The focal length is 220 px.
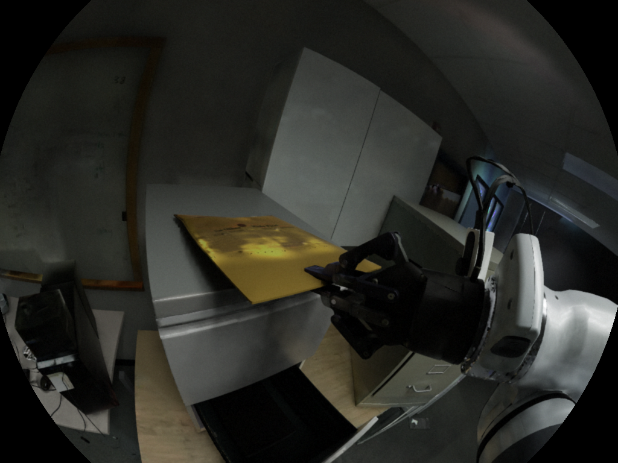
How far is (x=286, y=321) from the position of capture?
1.226 feet

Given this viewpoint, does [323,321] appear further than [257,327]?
Yes

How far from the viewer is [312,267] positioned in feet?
0.788

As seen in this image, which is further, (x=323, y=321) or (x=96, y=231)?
(x=96, y=231)

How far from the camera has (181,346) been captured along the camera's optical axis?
0.240 m

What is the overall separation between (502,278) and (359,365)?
94.9cm

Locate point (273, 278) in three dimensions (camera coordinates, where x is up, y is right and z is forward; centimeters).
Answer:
(-4.5, -3.4, 20.5)

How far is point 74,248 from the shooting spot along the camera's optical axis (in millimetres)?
647

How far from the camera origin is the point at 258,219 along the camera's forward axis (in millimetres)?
431

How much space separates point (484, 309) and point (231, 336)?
12.77 inches

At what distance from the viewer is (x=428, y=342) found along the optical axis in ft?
0.428

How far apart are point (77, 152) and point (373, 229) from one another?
1515 mm

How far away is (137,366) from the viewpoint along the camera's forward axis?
0.559 metres

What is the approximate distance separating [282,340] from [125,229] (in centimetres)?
92.9

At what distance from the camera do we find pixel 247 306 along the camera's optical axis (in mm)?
290

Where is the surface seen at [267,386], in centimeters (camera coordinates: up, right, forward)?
(-58.0, -15.7, 66.6)

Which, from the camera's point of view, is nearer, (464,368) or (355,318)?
(464,368)
